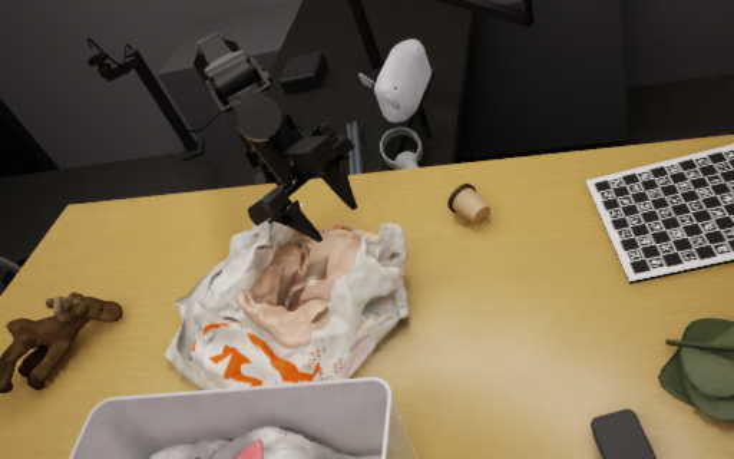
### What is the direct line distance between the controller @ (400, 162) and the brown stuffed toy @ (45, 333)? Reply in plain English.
Approximately 0.757 meters.

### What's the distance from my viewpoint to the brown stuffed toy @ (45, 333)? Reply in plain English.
1.075 meters or so.

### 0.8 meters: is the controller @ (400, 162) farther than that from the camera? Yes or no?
yes

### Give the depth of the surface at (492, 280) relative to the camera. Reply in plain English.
I'd say 0.938 meters.

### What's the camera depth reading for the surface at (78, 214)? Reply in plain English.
Depth: 1.453 meters.

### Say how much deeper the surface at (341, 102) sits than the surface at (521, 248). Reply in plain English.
0.701 meters.

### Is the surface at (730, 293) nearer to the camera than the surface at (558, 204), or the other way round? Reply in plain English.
It's the surface at (730, 293).

